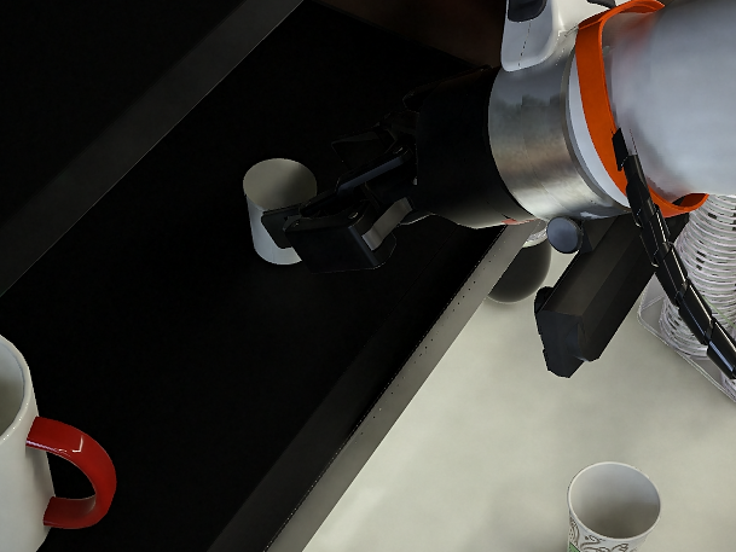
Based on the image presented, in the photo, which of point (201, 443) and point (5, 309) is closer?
point (201, 443)

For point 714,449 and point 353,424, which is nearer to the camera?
point 353,424

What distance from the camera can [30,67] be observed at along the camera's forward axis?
0.490 meters

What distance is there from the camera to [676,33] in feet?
1.970

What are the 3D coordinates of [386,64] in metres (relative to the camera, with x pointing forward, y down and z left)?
(0.960, -0.135, -0.012)

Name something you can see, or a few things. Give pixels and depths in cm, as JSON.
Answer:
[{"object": "white paper cup", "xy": [630, 509], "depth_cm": 144.5}]

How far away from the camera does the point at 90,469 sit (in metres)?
0.663

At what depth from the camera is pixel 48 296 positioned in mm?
819

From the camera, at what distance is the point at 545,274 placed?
1658 millimetres

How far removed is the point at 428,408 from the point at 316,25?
2.260 feet

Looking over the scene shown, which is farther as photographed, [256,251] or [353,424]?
[256,251]

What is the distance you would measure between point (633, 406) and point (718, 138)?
41.09 inches

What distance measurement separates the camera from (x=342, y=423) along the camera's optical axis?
0.767 metres

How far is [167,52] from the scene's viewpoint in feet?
1.634

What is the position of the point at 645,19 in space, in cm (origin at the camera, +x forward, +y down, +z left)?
(62.9, -10.7, -11.6)

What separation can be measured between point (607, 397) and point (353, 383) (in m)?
0.871

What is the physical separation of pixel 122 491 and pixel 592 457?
0.898 metres

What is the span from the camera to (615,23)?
2.111ft
